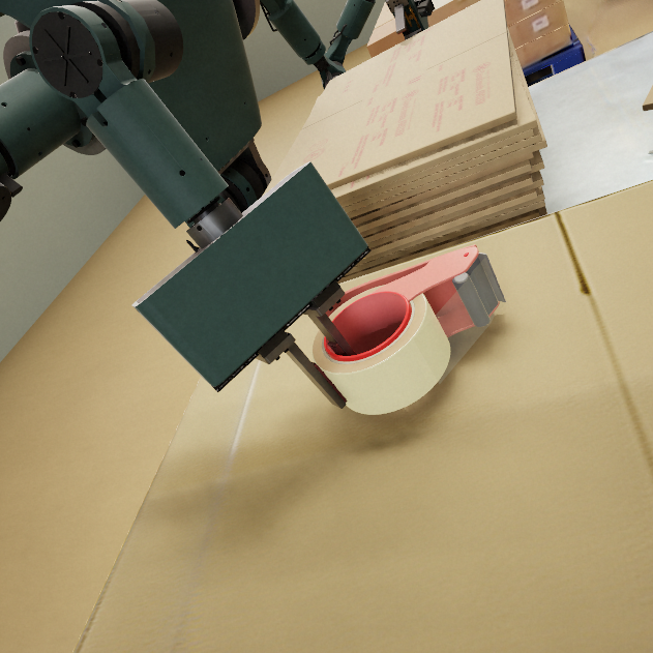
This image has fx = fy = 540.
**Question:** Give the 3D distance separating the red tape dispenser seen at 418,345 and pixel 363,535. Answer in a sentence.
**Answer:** The vector from the red tape dispenser seen at 418,345 to pixel 363,535 has a length of 13.3 cm.

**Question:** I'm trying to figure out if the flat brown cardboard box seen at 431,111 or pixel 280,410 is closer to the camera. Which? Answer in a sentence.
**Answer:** Comparing the flat brown cardboard box seen at 431,111 and pixel 280,410, the smaller distance from the camera belongs to pixel 280,410.

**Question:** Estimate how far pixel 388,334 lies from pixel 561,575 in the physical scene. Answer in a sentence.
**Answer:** Going straight from pixel 561,575 to pixel 388,334 covers 23.1 cm.

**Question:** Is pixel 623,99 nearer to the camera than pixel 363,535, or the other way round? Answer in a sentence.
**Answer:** In the depth comparison of pixel 363,535 and pixel 623,99, the closer one is pixel 363,535.

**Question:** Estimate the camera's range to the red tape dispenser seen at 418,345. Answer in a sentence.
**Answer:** From the lens, the red tape dispenser seen at 418,345 is about 37.9 cm away.

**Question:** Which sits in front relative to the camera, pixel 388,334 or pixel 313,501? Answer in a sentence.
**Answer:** Between pixel 388,334 and pixel 313,501, the one more in the foreground is pixel 313,501.

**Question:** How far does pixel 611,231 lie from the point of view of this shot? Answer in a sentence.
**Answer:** Pixel 611,231 is at a depth of 46.3 cm.

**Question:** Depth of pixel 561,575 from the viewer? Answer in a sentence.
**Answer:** In camera coordinates, pixel 561,575 has a depth of 28.0 cm.

